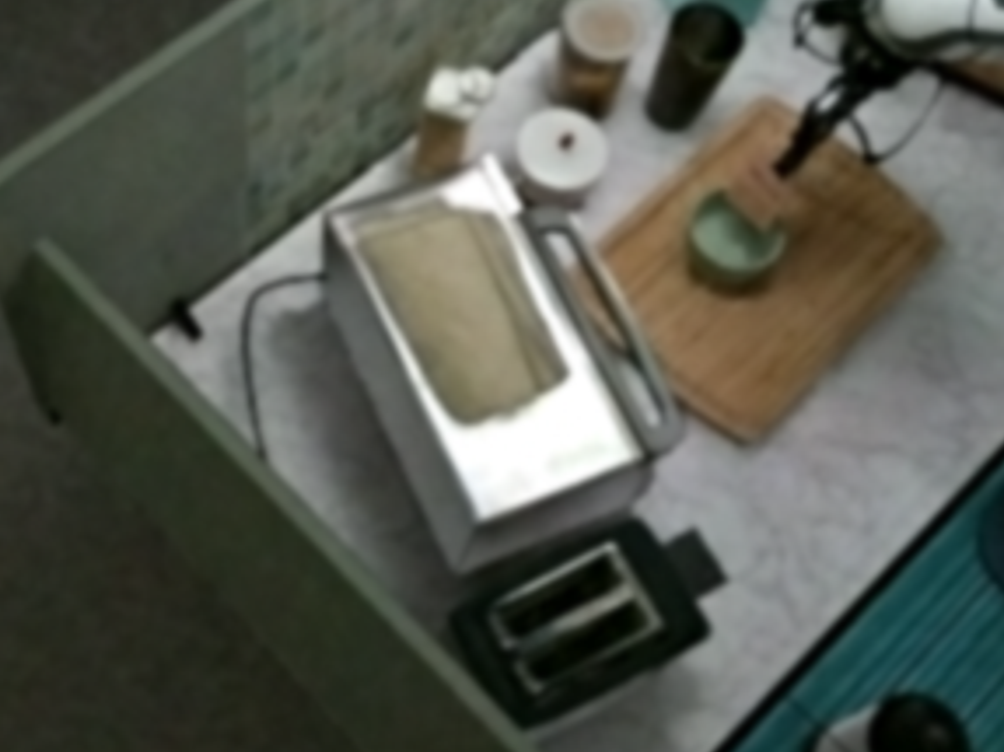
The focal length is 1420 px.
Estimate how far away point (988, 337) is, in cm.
172.7
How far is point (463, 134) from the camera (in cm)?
167.2
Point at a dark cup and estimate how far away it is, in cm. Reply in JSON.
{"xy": [690, 64], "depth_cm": 168.8}
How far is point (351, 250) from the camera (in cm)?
149.9
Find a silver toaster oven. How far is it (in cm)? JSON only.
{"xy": [519, 459], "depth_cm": 141.2}
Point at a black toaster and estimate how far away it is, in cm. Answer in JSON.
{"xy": [536, 638], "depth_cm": 136.2}
